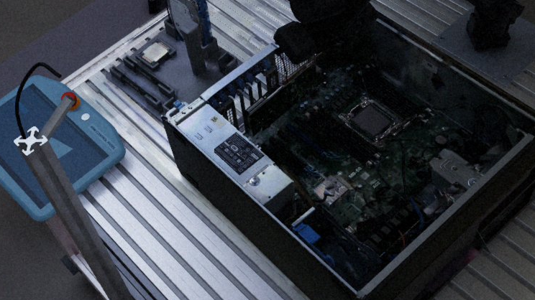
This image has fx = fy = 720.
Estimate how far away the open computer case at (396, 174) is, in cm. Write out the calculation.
Physical span ≈ 48.8 cm
Endpoints: (265, 46), (479, 254)
Span in pixels = √((479 − 265)² + (254 − 46)²) = 298 px
Depth = focal length × physical span ÷ span in pixels = 720 × 48.8 ÷ 298 = 117.9 cm
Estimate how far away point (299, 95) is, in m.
1.254
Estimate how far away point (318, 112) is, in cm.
131.8
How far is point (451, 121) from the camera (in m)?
1.278
